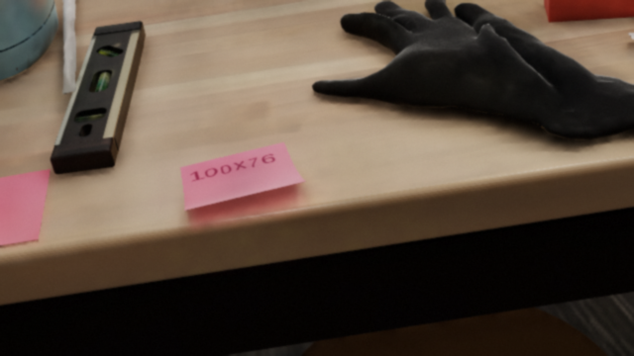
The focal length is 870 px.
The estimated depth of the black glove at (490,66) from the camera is 60.7 cm.
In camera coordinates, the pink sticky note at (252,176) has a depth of 57.7 cm.
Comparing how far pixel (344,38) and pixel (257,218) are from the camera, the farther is pixel (344,38).
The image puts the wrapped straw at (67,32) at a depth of 78.6 cm.
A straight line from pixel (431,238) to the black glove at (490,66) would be 12.9 cm long.
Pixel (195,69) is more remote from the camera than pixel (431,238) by 14.5 cm.
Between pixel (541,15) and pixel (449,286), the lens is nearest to pixel (449,286).
